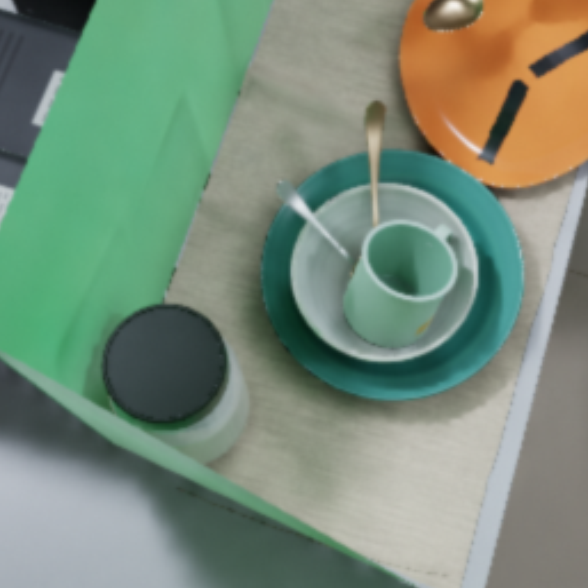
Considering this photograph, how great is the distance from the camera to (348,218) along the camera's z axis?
123.1 centimetres

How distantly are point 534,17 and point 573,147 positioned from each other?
0.15m

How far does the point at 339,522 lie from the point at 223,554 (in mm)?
108

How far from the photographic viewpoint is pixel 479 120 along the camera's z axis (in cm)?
130.1

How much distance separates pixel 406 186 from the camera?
47.57 inches

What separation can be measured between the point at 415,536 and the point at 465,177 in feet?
1.12

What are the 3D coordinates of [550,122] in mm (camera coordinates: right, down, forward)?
(256, -172, 1298)

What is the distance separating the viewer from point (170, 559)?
1198 mm

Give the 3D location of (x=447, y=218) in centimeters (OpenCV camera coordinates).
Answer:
(14.1, -7.0, 120.5)

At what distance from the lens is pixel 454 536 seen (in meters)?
1.19

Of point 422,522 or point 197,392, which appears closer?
point 197,392

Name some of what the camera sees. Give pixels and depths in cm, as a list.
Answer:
- gold spoon (465, 1): 126.8 cm
- light green mug (428, 268): 119.5 cm
- gold utensil (376, 126): 119.9 cm

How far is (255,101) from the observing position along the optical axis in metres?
1.32

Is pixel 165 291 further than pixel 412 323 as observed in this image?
Yes

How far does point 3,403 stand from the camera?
1.25 m

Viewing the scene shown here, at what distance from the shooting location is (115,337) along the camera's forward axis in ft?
3.56

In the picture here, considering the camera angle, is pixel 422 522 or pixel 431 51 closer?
pixel 422 522

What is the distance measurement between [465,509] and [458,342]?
0.15m
